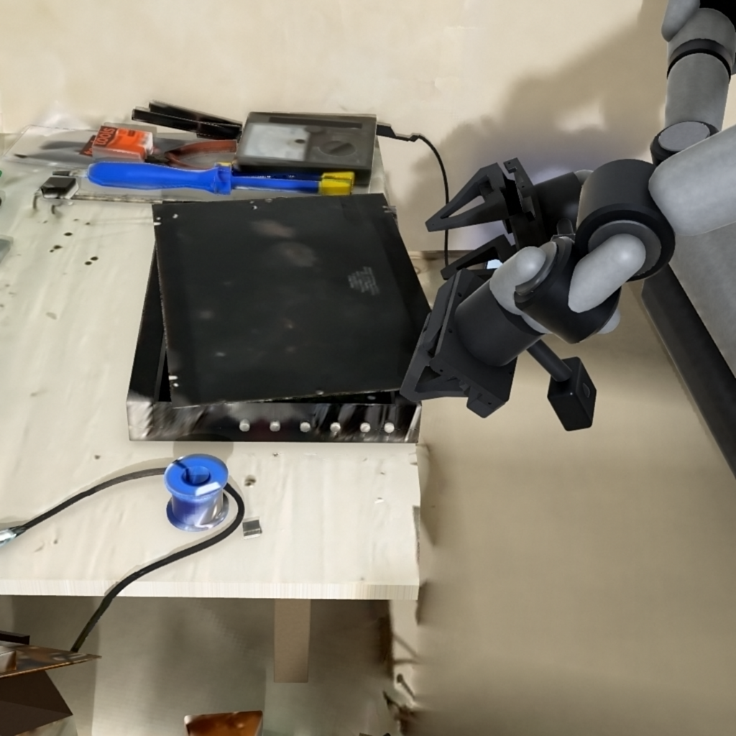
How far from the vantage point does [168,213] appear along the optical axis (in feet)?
4.006

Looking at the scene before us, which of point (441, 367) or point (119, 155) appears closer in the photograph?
point (441, 367)

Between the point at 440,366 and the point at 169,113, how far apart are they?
0.715 metres

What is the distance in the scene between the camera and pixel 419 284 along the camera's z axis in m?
1.139

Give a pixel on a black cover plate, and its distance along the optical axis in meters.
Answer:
[291, 277], 1.137 meters

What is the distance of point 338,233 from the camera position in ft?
3.959

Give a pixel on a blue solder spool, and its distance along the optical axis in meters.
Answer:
(187, 503), 0.919 meters

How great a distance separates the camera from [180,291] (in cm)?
111.0

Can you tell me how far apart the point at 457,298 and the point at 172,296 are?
0.320 metres

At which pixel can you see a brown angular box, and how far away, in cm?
[42,660], 85.2 cm

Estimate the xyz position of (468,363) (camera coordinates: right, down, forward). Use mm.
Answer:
(73, -3, 870)

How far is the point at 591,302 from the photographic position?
2.563ft

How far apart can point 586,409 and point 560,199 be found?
272mm

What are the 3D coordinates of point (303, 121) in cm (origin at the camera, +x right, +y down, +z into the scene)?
(-7.8, -29.7, 144.5)

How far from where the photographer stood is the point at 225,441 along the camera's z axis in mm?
1012

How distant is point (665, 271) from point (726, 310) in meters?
0.183

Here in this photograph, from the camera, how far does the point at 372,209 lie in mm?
1248

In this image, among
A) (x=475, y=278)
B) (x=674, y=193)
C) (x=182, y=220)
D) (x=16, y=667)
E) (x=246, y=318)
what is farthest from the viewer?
(x=182, y=220)

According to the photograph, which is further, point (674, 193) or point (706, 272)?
point (706, 272)

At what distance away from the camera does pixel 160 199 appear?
1.315 m
